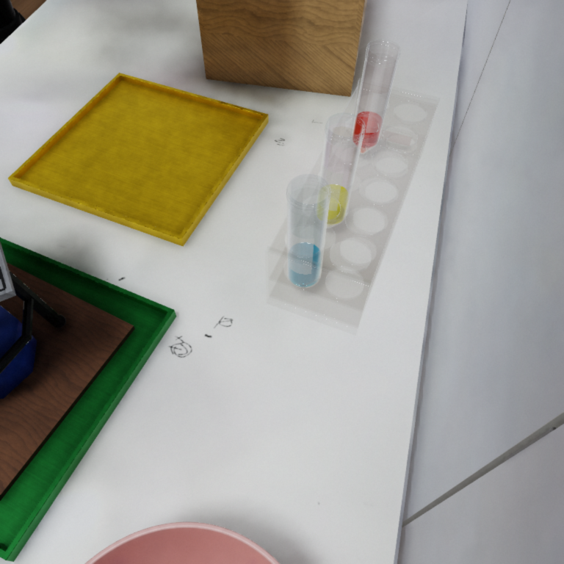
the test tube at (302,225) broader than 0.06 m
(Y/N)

N

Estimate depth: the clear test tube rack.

About 0.344 m

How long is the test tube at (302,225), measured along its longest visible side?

About 0.060 m

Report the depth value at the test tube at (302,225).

About 0.335 m

